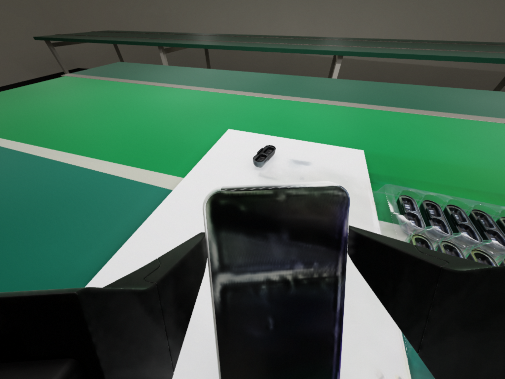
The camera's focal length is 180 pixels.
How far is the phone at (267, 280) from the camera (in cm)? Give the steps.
Actual size ≈ 7.8 cm
Edges: (209, 280), (345, 280)
Size in pixels = 345 - 209 = 136 px
Depth = focal length × actual size / size in pixels = 180 × 7.8 / 136 = 10.3 cm
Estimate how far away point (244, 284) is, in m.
0.103
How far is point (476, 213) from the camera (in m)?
0.268
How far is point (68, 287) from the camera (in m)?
0.210
